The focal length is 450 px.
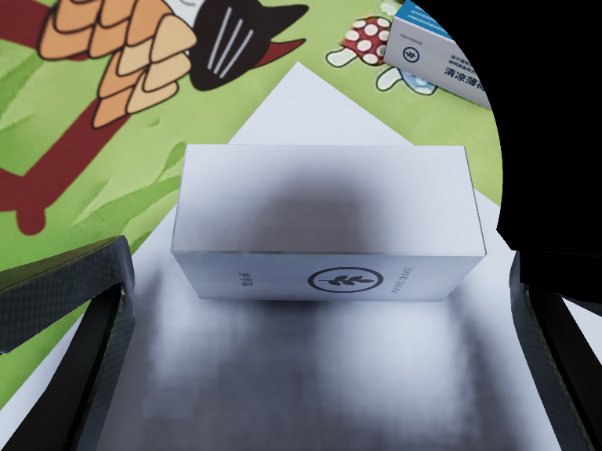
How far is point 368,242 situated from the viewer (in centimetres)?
11.6

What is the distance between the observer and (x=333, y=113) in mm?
188

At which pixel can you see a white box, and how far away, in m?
(413,195), 0.123 m

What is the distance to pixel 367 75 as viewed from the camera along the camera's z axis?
214mm

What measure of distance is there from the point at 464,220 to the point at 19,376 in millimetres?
150

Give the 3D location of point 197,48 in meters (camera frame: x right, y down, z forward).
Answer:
(-0.048, -0.082, 0.206)

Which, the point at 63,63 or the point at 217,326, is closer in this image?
the point at 217,326

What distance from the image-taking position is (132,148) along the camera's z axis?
0.619ft

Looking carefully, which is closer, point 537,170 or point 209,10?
point 537,170

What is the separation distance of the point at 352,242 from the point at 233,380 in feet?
0.20

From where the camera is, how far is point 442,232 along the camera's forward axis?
0.12 m

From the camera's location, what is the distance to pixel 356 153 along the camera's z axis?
129 mm

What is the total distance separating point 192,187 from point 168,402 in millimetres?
67

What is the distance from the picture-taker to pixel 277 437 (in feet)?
0.43

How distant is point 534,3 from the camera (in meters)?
0.01

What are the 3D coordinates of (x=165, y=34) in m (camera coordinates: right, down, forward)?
(-0.061, -0.086, 0.199)

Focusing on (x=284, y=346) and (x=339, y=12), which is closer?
(x=284, y=346)

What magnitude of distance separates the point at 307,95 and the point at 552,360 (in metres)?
0.14
